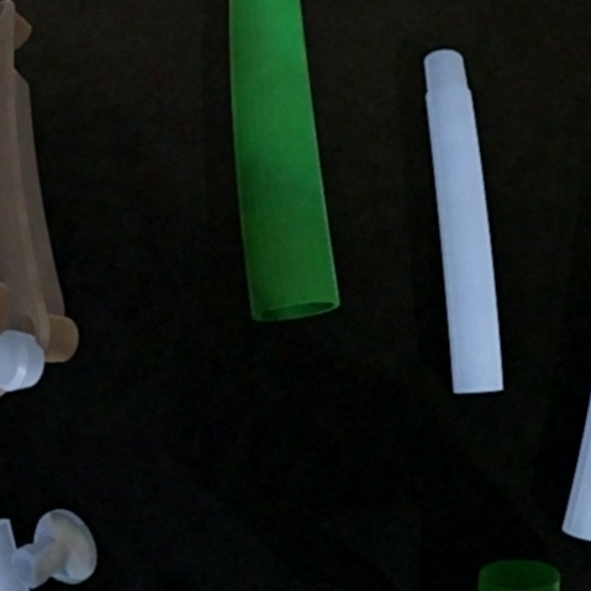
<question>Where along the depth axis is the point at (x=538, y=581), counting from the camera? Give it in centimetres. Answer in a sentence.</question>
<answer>From the lens, the point at (x=538, y=581) is about 14.2 cm away.</answer>
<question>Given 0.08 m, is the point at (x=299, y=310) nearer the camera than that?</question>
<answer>no</answer>
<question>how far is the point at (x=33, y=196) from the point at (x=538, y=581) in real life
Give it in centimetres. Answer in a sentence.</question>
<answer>The segment joining the point at (x=538, y=581) and the point at (x=33, y=196) has a length of 27.4 cm.</answer>
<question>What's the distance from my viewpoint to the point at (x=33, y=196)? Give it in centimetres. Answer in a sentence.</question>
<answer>The camera is separated from the point at (x=33, y=196) by 20.9 cm.</answer>
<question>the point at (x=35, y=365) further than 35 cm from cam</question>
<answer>no</answer>
